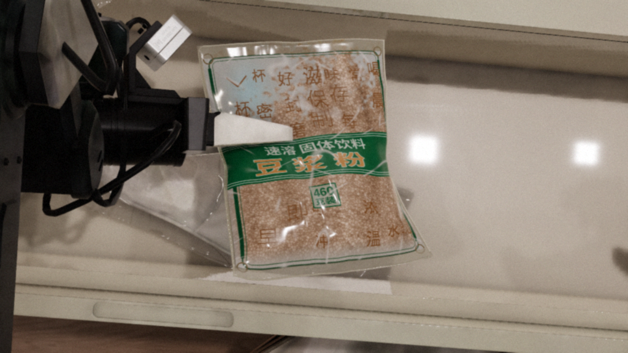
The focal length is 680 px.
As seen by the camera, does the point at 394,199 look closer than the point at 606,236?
Yes

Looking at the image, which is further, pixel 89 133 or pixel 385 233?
pixel 385 233

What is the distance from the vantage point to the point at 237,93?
2.014 feet

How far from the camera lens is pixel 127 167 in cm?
74.0

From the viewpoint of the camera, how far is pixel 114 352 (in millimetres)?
1107

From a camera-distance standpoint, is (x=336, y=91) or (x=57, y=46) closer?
(x=57, y=46)

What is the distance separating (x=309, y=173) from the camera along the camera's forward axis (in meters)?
0.60

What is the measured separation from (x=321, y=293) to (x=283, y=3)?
0.26 metres

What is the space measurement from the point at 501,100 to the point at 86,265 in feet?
1.62

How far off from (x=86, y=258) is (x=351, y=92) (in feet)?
1.12

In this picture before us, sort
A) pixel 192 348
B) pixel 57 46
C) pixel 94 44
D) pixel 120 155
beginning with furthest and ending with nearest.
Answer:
pixel 192 348
pixel 120 155
pixel 94 44
pixel 57 46

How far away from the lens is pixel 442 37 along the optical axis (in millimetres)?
692

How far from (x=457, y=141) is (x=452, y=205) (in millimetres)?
74

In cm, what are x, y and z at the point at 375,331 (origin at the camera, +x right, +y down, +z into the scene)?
(5.1, 13.1, 56.8)

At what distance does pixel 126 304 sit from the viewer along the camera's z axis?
559 millimetres

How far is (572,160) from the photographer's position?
792 millimetres

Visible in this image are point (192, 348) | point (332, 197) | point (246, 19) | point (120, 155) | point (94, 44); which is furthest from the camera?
point (192, 348)

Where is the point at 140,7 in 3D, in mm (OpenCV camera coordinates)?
(-174, -169, 676)

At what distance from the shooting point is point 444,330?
572mm

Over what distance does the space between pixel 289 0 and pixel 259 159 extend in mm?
141

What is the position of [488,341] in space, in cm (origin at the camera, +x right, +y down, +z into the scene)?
(14.8, 14.0, 57.3)

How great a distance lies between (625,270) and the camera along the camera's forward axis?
78.8 cm

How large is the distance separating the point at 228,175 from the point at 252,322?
0.13 m
